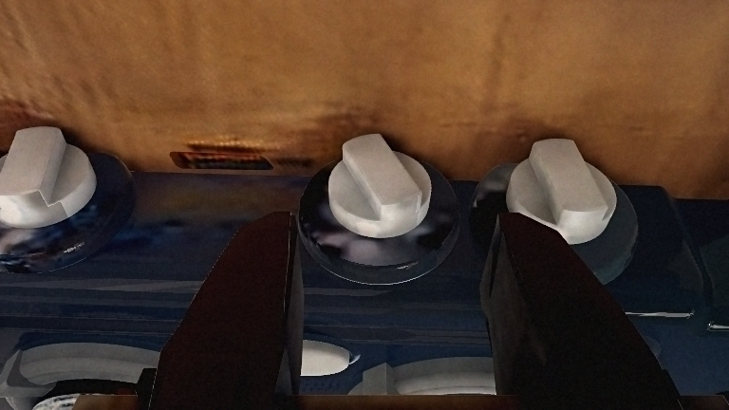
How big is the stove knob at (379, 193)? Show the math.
True span: about 2.8 cm
Edge pixels: (337, 163), (420, 222)
Span in the image = sqrt((420 - 337)^2 + (222 - 163)^2) = 102 px
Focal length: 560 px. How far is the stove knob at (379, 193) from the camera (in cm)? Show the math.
Distance from the camera = focal length * true span / span in the image = 560 * 2.8 / 102 = 15.4 cm
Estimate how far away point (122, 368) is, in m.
0.160
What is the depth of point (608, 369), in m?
0.081
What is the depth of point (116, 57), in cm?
14.3
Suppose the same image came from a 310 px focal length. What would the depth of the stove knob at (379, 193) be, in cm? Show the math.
Distance from the camera = focal length * true span / span in the image = 310 * 2.8 / 102 = 8.5 cm
